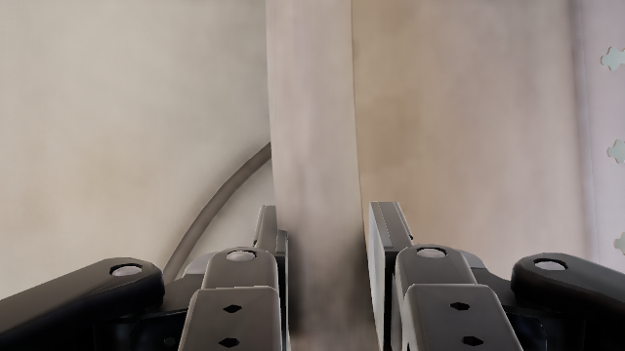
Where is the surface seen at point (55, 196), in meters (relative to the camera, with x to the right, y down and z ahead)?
(-0.087, 0.007, 0.226)

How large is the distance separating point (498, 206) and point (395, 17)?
10.7cm

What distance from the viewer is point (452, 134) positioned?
30.3 cm

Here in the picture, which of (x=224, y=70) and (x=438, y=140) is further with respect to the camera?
(x=438, y=140)

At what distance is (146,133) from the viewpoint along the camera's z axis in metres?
0.25

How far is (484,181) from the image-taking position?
0.32 metres

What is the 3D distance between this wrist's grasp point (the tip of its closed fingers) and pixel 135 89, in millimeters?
119

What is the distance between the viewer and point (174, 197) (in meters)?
0.25

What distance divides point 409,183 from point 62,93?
141 mm

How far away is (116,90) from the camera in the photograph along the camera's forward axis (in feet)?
0.79

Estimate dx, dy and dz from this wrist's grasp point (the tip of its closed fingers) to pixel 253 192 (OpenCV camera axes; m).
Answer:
(-0.028, -0.010, 0.111)

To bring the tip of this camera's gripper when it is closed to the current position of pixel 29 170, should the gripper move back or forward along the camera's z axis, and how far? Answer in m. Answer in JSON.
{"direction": "forward", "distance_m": 0.061}

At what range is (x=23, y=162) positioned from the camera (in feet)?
0.72

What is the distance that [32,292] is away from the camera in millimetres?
99

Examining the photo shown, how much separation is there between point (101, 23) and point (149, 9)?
0.02 m

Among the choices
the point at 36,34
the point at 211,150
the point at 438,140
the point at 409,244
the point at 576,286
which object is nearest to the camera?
the point at 576,286

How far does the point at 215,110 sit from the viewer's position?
26.2 centimetres

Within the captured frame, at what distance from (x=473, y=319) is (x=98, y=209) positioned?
18.0 centimetres

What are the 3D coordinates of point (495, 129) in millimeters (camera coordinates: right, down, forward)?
(89, -23, 326)

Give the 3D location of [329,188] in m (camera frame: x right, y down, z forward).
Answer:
(0.004, 0.003, 0.137)

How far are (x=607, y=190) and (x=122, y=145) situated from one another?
26.9cm

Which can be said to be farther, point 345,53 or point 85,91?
point 85,91

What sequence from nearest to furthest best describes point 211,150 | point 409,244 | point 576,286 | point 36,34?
point 576,286, point 409,244, point 36,34, point 211,150

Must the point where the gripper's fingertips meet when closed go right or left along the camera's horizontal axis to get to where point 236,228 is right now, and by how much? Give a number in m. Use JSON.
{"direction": "left", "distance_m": 0.034}

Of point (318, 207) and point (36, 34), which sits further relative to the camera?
point (36, 34)

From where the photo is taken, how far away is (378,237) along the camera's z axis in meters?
0.14

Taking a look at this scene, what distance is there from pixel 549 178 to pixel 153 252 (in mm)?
217
